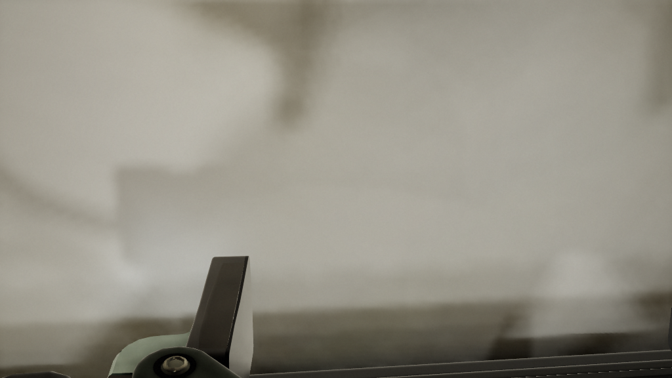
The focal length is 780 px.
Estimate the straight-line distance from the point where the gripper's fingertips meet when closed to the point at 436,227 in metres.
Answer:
0.050

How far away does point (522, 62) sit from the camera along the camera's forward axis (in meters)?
0.207

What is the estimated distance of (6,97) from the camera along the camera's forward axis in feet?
0.662

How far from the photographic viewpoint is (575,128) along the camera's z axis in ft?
0.703

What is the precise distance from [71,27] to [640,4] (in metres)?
0.146

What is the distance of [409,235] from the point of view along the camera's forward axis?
0.221 meters

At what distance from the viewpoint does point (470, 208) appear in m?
0.220

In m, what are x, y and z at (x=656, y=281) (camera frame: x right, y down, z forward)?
(0.095, 0.027, 0.231)

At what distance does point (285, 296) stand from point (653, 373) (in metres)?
0.103

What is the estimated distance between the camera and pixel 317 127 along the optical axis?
0.688 ft

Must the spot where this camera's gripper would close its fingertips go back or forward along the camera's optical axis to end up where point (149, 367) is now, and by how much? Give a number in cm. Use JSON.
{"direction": "back", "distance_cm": 6.1}

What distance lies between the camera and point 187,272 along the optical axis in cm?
22.1

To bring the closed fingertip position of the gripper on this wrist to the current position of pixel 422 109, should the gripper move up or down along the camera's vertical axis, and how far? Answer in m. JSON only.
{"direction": "up", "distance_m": 0.039}

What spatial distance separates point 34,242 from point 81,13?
6.4cm

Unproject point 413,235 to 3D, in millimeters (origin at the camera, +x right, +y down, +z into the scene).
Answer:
(22, 13, 221)

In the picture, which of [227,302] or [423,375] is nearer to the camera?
[227,302]

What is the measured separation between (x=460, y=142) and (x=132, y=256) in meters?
0.096

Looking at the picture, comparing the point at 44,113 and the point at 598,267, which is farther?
the point at 598,267

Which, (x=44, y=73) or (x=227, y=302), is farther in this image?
(x=44, y=73)

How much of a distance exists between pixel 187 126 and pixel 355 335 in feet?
0.256

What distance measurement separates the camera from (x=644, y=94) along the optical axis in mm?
212

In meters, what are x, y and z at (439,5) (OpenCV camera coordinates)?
(0.027, -0.047, 0.201)

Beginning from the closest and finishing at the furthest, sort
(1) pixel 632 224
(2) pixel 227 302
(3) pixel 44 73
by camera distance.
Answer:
(2) pixel 227 302 < (3) pixel 44 73 < (1) pixel 632 224

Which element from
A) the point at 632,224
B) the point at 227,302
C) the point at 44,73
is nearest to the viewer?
the point at 227,302

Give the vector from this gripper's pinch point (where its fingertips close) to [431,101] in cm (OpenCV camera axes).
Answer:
(0.0, -4.2, 3.8)

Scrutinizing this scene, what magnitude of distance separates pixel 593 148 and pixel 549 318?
5.3 cm

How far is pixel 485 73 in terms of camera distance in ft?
0.682
